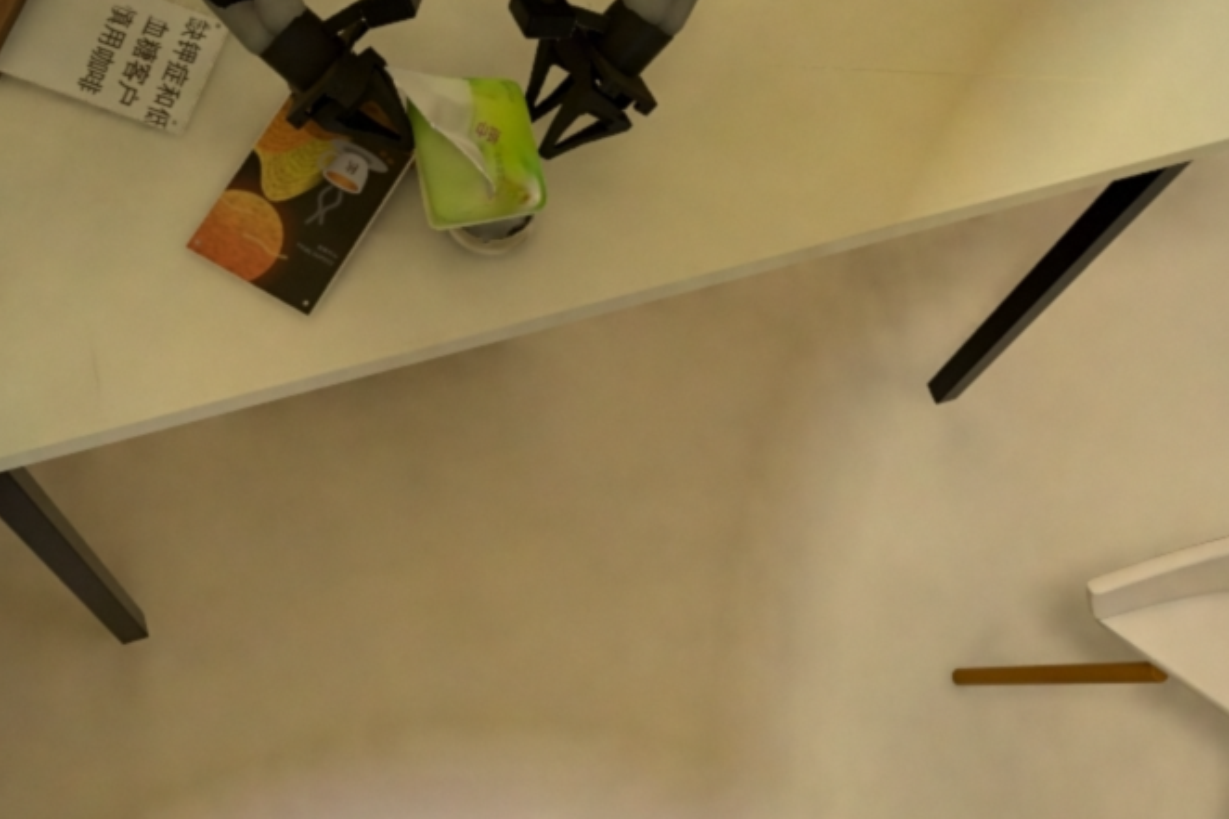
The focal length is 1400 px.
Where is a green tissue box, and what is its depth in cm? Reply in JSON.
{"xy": [487, 181], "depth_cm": 114.3}
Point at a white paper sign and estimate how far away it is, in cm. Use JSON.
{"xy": [67, 25], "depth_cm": 127.7}
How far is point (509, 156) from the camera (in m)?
1.168
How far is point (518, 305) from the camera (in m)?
1.241
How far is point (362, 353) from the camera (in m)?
1.212
